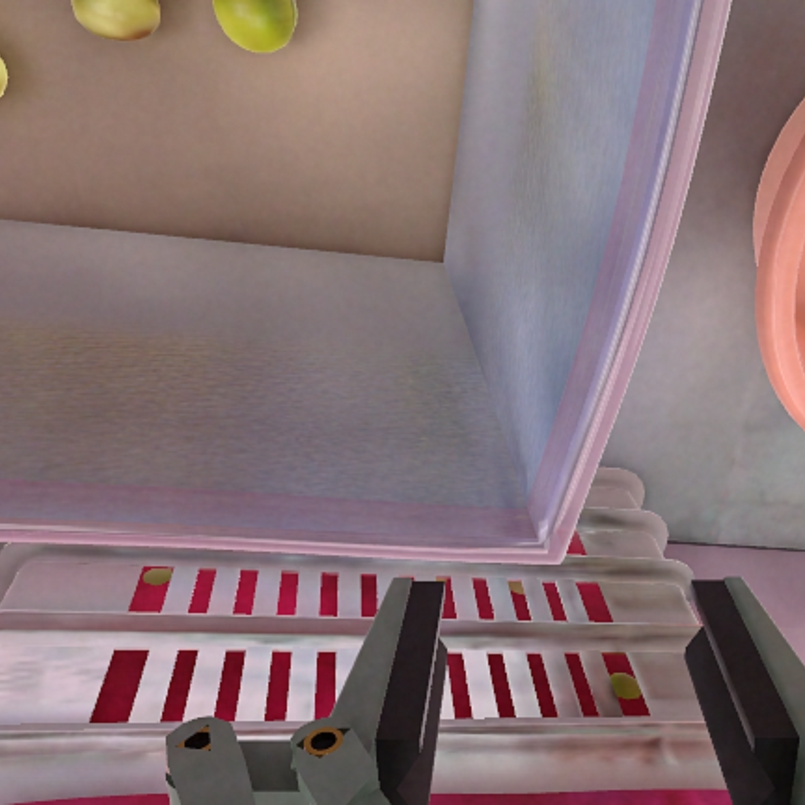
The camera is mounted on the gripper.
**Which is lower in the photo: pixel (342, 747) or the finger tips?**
pixel (342, 747)

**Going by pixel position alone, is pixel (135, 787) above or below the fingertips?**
below

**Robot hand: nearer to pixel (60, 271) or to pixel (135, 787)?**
pixel (135, 787)

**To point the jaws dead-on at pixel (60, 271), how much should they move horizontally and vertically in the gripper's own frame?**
left 0.221 m / up 0.050 m

